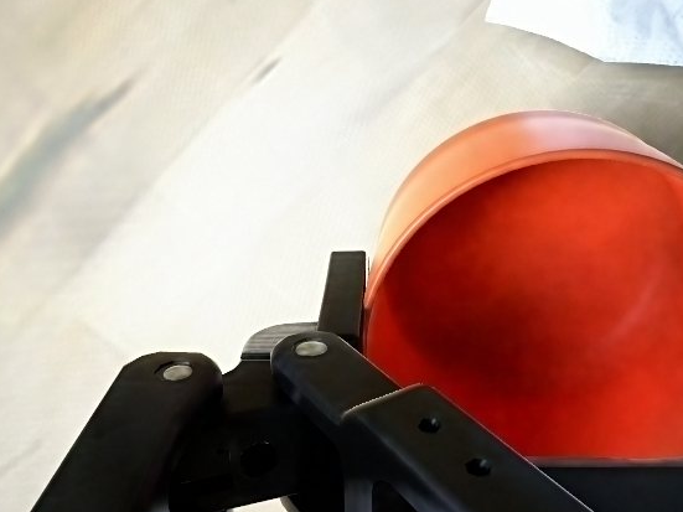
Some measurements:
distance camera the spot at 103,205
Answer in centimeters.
Estimated at 24.6 cm.
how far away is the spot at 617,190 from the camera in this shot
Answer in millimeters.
172 mm.
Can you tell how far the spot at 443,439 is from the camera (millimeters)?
About 90 mm from the camera.
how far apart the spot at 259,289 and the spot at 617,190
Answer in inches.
4.7 in
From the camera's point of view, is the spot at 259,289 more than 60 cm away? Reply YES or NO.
NO
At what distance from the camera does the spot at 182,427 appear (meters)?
It's about 0.104 m away.
